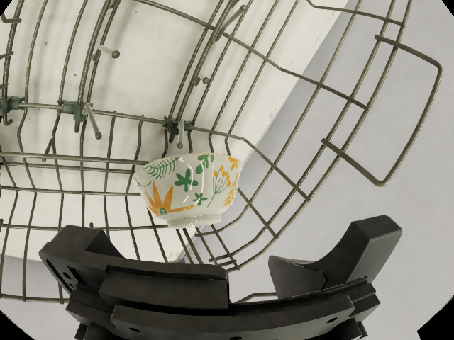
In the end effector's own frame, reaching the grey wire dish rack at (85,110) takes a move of 0.108 m left, 0.129 m up and 0.016 m forward.
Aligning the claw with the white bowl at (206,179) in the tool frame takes 0.017 m left and 0.062 m up.
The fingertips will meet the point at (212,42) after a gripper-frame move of 0.011 m left, 0.183 m up and 0.072 m forward.
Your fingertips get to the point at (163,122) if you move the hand 0.063 m left, 0.106 m up and 0.082 m forward.
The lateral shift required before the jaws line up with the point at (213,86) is 0.013 m left.
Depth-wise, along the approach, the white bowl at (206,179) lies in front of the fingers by 0.035 m.
